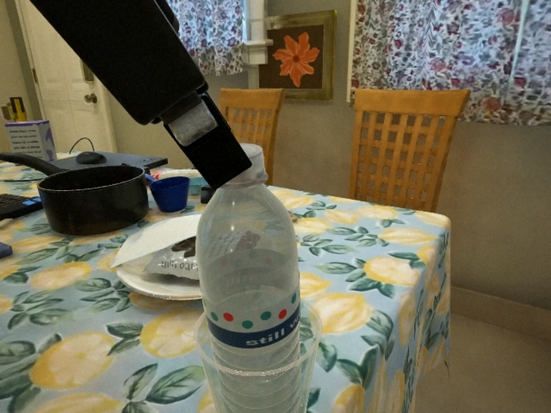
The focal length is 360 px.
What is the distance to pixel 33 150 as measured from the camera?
3.859 ft

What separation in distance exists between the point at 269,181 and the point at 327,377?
130.6cm

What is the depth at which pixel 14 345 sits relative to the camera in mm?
385

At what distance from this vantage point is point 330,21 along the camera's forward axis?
58.96 inches

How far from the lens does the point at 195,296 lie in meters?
0.414

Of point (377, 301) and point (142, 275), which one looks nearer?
point (377, 301)

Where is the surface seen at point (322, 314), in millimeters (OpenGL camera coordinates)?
(54, -125, -421)

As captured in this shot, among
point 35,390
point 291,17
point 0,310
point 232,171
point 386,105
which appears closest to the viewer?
point 232,171

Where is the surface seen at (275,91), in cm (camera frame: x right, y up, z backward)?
(0.2, 48.4, -153.4)

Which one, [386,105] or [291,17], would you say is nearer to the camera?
[386,105]

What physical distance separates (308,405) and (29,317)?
1.123 ft

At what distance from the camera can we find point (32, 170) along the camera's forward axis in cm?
111.9

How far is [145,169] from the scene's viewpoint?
92.4 cm

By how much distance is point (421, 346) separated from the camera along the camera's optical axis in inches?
24.70

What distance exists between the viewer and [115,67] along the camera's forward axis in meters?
0.107

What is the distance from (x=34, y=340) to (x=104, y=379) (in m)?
0.114

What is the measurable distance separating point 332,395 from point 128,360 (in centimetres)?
20.1

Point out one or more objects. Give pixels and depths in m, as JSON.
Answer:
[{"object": "mouse", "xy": [85, 155], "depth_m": 1.096}, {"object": "clear water bottle", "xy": [228, 232], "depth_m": 0.198}, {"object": "white paper", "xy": [187, 227], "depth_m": 0.512}, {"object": "chair", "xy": [420, 103], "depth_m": 1.306}, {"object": "black pot", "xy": [116, 197], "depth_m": 0.645}, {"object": "blue scoop", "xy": [166, 194], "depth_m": 0.719}]
